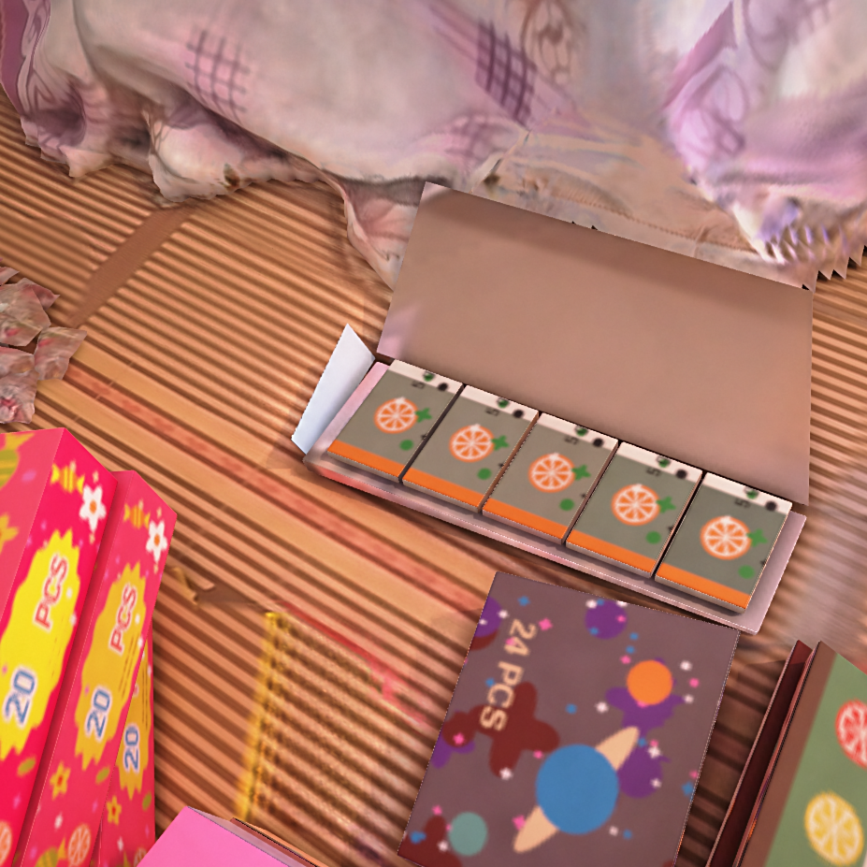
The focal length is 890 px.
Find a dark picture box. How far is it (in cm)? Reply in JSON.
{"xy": [624, 721], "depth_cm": 40.5}
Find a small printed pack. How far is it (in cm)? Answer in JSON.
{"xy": [634, 510], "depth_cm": 48.6}
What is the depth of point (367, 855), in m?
0.430
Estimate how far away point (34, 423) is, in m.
0.583
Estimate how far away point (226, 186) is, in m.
0.661
